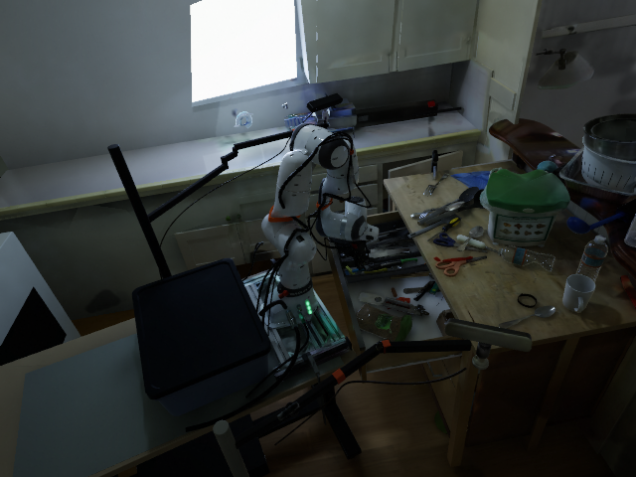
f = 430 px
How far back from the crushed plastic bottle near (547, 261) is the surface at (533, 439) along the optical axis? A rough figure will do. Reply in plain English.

The front-to-back separation from the crushed plastic bottle near (547, 261) back to the surface at (533, 439) is 35 centimeters.

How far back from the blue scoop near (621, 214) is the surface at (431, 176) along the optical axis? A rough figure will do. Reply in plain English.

The front-to-back separation from the blue scoop near (621, 214) back to the surface at (431, 176) is 65 centimeters.

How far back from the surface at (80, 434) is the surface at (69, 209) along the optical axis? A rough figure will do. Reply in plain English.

The front-to-back separation from the surface at (80, 434) back to the surface at (69, 209) is 101 centimeters.

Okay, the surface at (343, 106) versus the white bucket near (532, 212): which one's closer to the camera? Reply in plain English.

Comparing the surface at (343, 106) with the white bucket near (532, 212), the nearer to the camera is the white bucket near (532, 212).

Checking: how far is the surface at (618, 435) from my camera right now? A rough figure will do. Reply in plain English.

The distance between the lens and the surface at (618, 435) is 175 centimeters.

